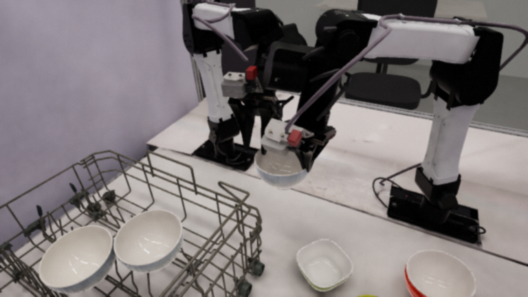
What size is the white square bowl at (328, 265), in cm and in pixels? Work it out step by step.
Actual span ≈ 10.3 cm
Edges: (310, 243), (338, 285)
Span in pixels = √((338 − 310)² + (285 − 243)²) = 50 px
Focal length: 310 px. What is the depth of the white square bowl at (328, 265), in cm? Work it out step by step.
Distance from the camera = focal length × actual span / span in pixels = 310 × 10.3 / 50 = 63.9 cm
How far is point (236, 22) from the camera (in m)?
0.601
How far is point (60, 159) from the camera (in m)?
0.829
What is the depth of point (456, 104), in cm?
53.7
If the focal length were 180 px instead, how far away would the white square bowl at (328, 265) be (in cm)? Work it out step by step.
Distance from the camera = focal length × actual span / span in pixels = 180 × 10.3 / 50 = 37.1 cm
